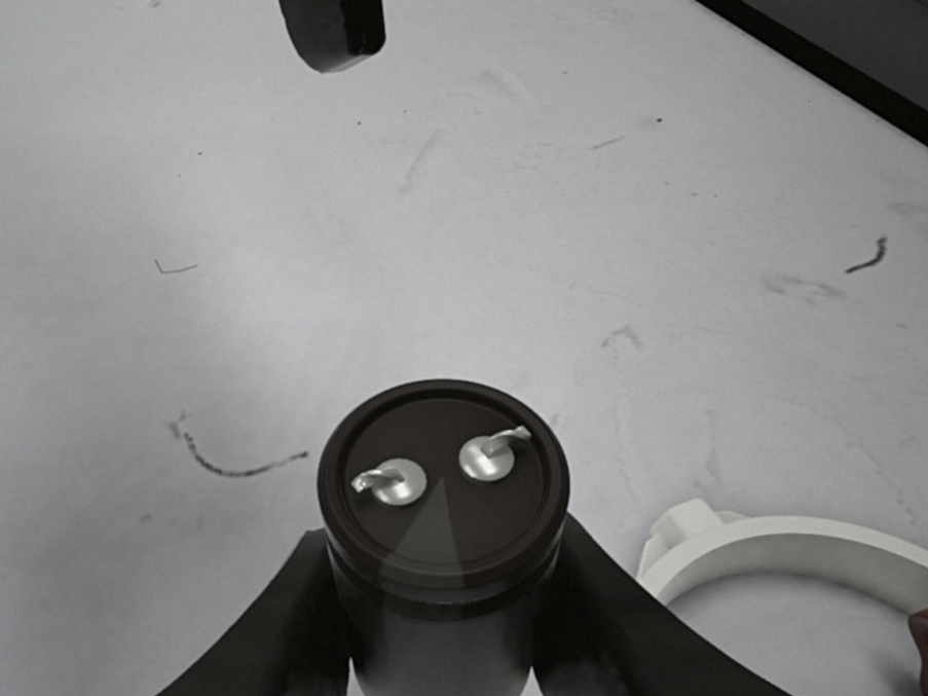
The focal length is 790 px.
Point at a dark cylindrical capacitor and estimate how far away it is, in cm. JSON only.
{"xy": [454, 597], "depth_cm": 8.1}
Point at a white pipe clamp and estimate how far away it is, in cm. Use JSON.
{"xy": [713, 546], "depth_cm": 20.7}
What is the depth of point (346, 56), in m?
0.101
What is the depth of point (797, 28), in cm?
42.7
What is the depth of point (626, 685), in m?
0.078
